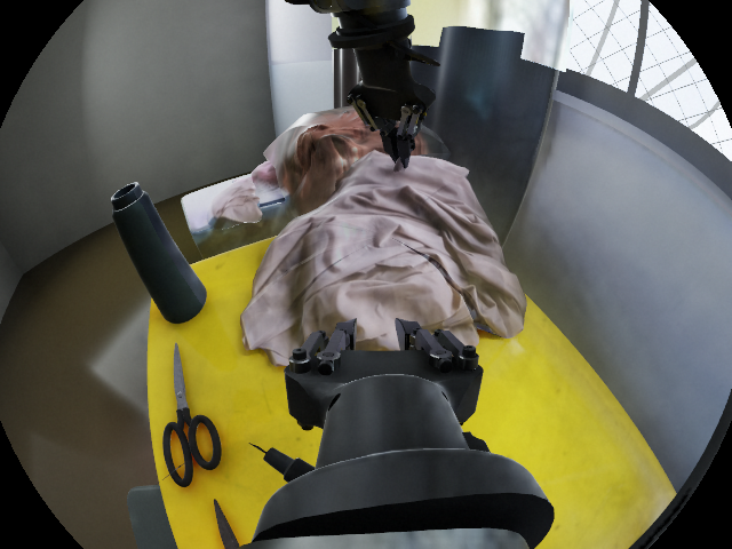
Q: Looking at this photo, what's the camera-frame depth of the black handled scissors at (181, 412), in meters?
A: 0.205
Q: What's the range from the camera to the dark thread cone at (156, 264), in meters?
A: 0.231
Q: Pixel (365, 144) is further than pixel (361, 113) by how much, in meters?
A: 0.177
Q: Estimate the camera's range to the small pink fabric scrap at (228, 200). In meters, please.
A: 0.439
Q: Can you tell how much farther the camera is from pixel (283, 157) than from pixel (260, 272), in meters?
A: 0.168
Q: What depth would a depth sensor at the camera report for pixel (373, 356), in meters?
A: 0.133
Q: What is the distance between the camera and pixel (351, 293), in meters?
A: 0.266
